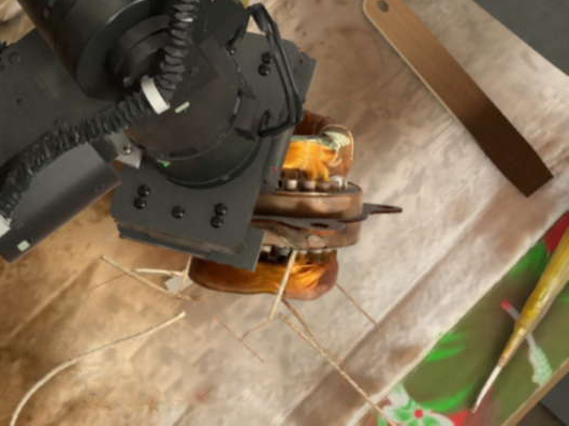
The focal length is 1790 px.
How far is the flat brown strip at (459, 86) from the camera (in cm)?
102.9
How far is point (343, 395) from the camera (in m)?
1.00
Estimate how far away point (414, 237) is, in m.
1.02
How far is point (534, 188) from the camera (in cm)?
100.2
